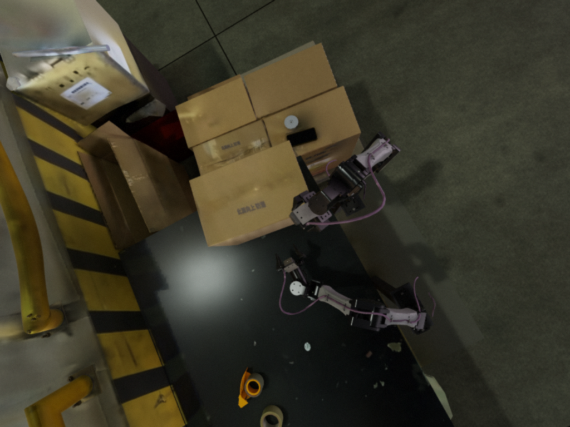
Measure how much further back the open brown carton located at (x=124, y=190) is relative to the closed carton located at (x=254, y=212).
I'd say 29.0 inches.
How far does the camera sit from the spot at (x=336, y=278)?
The depth is 46.6 inches.
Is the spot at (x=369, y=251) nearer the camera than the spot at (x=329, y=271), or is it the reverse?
The spot at (x=329, y=271), by the look of it.
